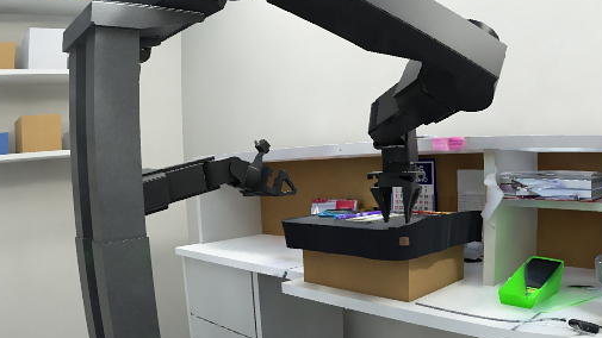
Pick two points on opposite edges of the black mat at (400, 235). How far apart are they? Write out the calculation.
Actual span ≈ 45.9 cm
Edges: (285, 238), (481, 234)
Span in the image = √((481 - 285)² + (238 - 234)²) = 196 px
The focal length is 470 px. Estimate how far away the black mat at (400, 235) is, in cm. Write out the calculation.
Depth = focal length · actual span / span in the image = 470 · 45.9 / 196 = 110.1 cm
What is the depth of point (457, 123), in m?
1.42
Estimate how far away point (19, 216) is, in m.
1.93
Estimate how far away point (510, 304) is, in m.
0.88
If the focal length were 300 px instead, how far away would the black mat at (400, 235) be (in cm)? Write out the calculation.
Depth = focal length · actual span / span in the image = 300 · 45.9 / 196 = 70.3 cm
